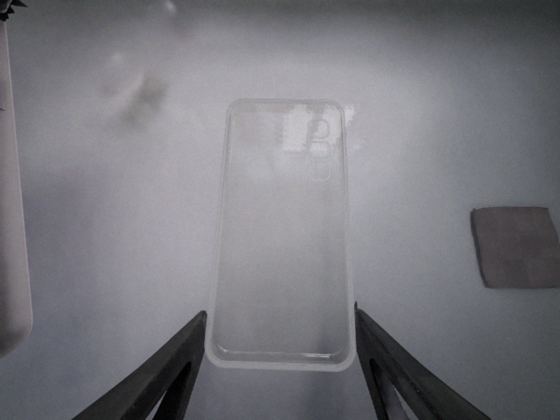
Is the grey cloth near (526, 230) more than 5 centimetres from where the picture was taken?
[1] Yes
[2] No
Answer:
[1] Yes
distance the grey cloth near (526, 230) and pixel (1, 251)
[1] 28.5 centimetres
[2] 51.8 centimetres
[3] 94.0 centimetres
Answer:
[1] 28.5 centimetres
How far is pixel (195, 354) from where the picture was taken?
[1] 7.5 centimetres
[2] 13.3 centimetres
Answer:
[1] 7.5 centimetres
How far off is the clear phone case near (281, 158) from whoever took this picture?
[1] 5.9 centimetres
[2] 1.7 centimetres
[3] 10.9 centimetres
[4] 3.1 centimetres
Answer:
[3] 10.9 centimetres
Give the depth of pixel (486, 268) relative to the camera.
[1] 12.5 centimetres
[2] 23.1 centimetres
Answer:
[1] 12.5 centimetres
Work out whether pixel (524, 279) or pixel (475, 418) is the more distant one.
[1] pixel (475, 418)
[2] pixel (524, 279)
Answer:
[2] pixel (524, 279)
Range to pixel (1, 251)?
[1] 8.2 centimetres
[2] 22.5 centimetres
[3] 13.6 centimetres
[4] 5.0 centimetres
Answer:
[4] 5.0 centimetres
